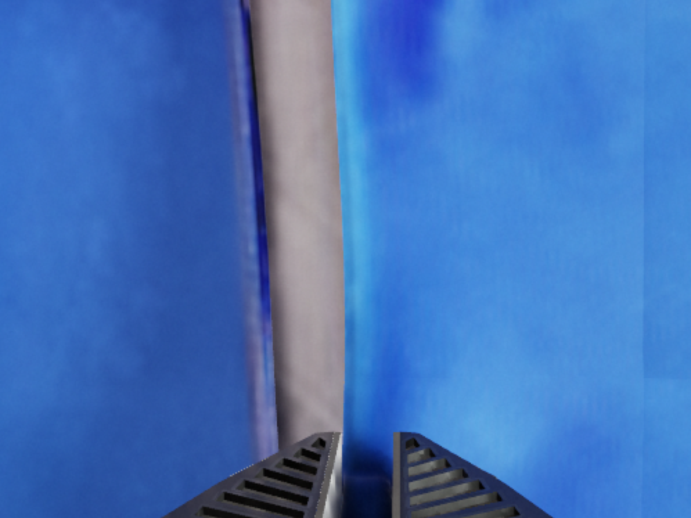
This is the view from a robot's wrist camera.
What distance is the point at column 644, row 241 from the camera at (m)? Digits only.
0.217
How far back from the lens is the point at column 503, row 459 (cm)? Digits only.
20.4
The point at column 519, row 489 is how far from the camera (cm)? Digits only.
20.5
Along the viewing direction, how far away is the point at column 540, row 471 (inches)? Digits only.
8.2
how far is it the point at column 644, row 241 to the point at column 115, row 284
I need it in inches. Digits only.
4.6
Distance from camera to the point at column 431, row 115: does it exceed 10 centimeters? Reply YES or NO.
YES.
